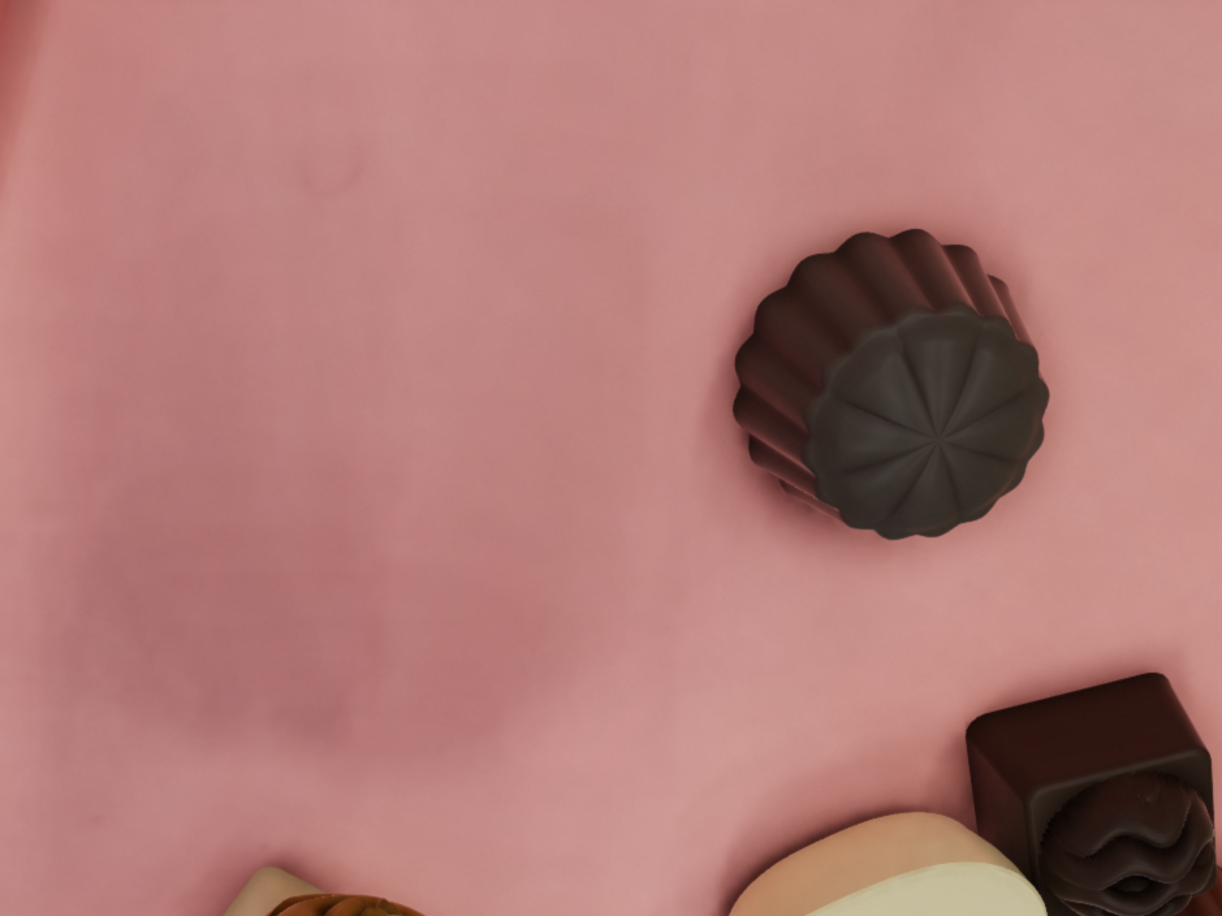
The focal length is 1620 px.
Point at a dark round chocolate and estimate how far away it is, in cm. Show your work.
Pixel: (903, 341)
Opposite edges: (826, 252), (950, 530)
Apparent size = sqrt((950 - 826)^2 + (530 - 252)^2) = 304 px
Real size ≈ 2.9 cm
Depth = focal length * real size / apparent size = 1620 * 2.9 / 304 = 15.5 cm
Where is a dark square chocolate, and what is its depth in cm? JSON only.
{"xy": [1113, 793], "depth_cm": 16.7}
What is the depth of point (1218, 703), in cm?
18.1
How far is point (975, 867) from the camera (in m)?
0.169
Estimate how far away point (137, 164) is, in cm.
14.9
